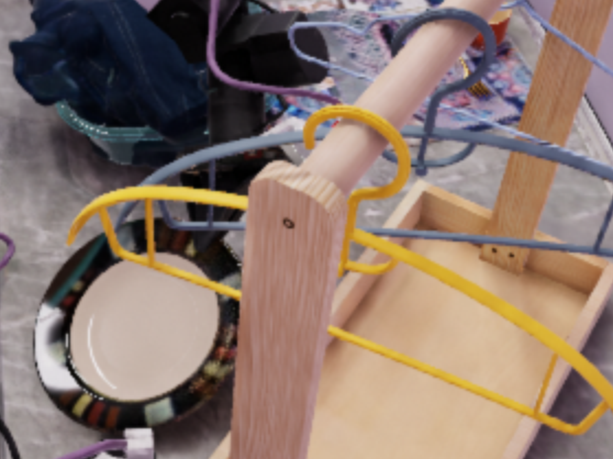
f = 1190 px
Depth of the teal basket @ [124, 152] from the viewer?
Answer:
Roughly 4.4 ft
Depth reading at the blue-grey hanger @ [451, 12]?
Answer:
Roughly 2.2 ft
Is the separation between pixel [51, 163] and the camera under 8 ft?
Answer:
Yes
